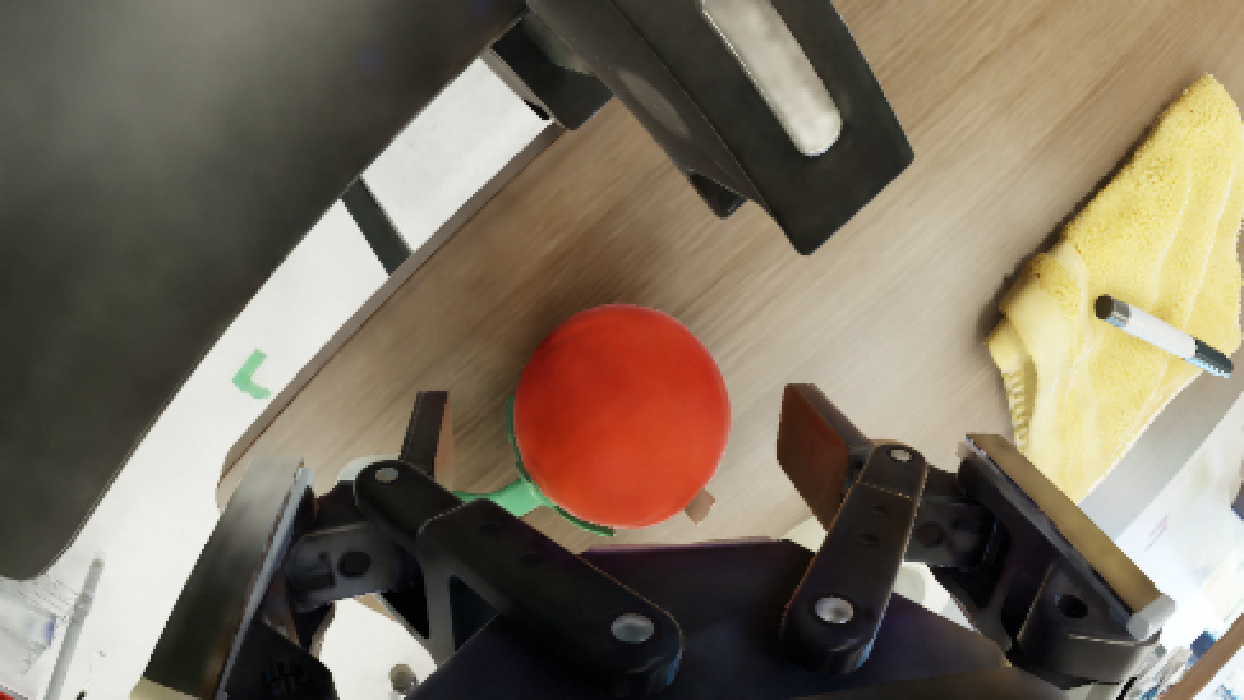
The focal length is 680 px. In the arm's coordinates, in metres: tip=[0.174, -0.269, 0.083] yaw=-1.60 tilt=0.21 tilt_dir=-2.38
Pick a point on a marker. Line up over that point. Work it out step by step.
Marker: at (1155, 328)
Going straight down, the gripper lands at: (593, 363)
Error right in the picture ≈ 0.228 m
Error up in the picture ≈ 0.015 m
Picture right, in the arm's axes = (cos(yaw), sin(yaw)) = (cos(-1.60), sin(-1.60)) = (-0.029, -1.000)
Picture up, in the arm's axes = (-sin(yaw), cos(yaw)) = (1.000, -0.029)
Move = error right · picture right + error up · picture up = 0.228 · (-0.029, -1.000) + 0.015 · (1.000, -0.029) = (0.008, -0.228) m
Goal = tip + move = (0.174, -0.269) + (0.008, -0.228) = (0.182, -0.497) m
Length of the move = √(0.008² + (-0.228)²) = 0.228 m
Lined up before moving (within 0.02 m)? 0.228 ≥ 0.02, so no
